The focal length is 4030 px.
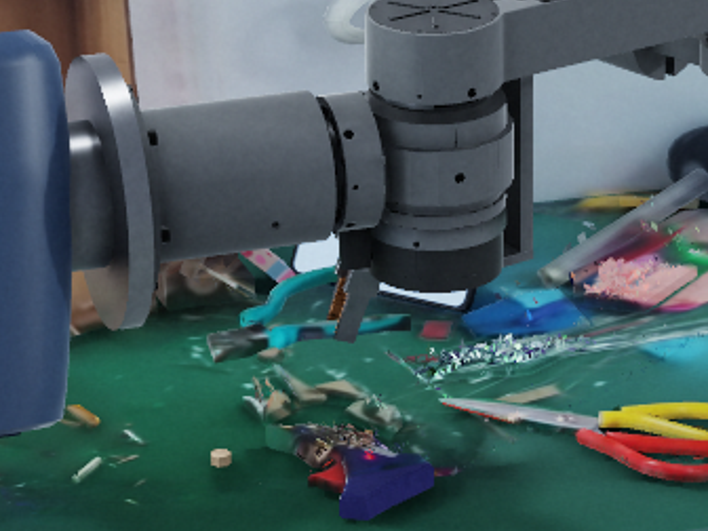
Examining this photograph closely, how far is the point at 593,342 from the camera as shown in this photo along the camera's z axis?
3152 mm

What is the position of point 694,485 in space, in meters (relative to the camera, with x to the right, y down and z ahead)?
(0.247, 0.160, 2.926)

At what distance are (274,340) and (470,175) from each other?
0.502 m

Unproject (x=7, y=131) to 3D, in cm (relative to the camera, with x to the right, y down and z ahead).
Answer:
(-20.1, -7.8, 234.0)

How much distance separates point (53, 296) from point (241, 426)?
0.675m

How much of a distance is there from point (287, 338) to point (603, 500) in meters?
0.256

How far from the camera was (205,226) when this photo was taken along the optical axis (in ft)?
7.921

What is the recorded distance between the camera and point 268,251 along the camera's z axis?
325.3cm

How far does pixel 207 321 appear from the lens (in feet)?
10.490

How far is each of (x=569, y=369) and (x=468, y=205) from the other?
2.159 feet

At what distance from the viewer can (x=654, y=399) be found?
3.058 metres

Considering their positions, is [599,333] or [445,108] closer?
[445,108]

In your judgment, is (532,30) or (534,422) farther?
(534,422)

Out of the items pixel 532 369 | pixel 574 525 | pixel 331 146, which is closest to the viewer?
pixel 331 146

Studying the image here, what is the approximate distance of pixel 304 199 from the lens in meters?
2.425

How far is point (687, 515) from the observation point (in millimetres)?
2884

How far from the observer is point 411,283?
97.84 inches
